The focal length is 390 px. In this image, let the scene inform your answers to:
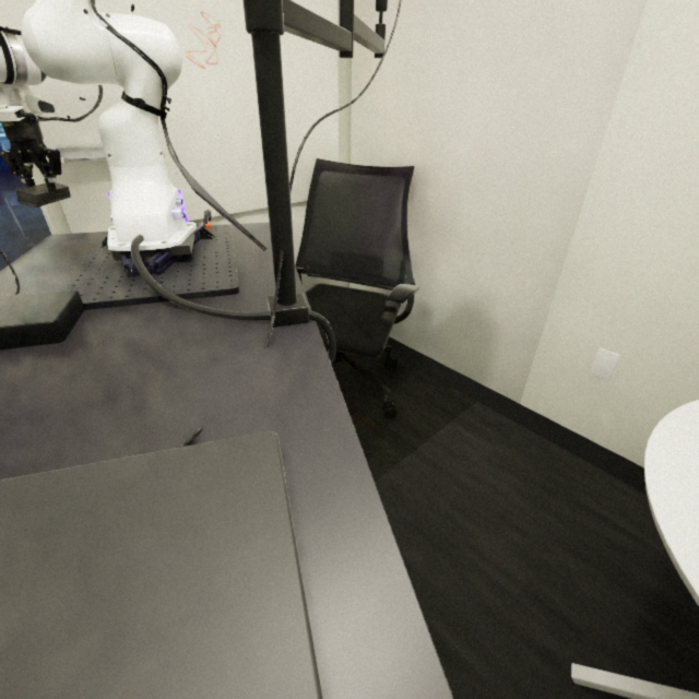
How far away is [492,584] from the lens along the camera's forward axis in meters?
1.217

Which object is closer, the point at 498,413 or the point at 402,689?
the point at 402,689

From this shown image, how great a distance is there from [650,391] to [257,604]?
1.577 m

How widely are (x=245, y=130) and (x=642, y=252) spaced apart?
1517mm

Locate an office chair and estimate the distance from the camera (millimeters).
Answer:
(356, 210), 1853 millimeters

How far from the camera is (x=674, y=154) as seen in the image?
1.103 meters

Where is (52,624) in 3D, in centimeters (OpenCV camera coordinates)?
(-18.8, 17.5, 24.6)

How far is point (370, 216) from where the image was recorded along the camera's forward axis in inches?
72.30

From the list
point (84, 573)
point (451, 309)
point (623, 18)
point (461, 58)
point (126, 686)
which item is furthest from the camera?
point (451, 309)

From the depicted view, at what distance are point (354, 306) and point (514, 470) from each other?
3.198 ft

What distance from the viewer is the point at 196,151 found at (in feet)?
4.864

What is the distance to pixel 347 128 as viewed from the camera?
1927 mm

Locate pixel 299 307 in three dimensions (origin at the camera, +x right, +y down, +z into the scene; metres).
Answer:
(-0.079, -0.066, 0.613)

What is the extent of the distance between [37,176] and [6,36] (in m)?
0.508

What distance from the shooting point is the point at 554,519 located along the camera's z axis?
1.411 metres

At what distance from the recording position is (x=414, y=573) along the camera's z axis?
4.078 ft

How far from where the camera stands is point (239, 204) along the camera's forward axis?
168.5 cm

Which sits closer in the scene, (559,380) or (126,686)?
(126,686)
